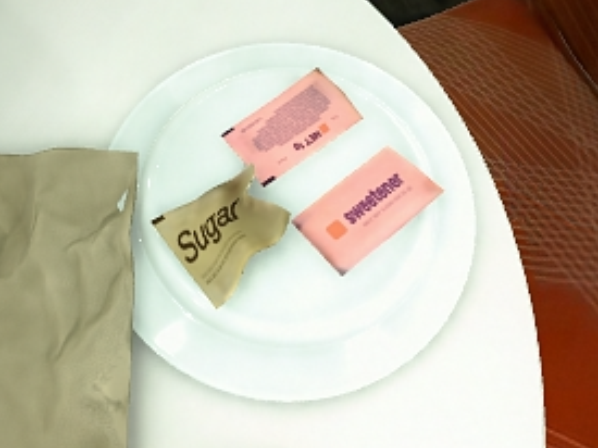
Determine whether the white plate seen at column 290, row 314 is located at a distance greater than 300 mm from the camera. Reply YES or NO. Answer: NO.
Determine whether the pink packet seen at column 318, row 107 is located at a distance greater than 340 mm from the camera. Reply YES or NO. Answer: NO.
Determine whether the brown napkin seen at column 42, row 349 is located at a distance greater than 100 mm from the camera. Reply YES or NO. Answer: YES.
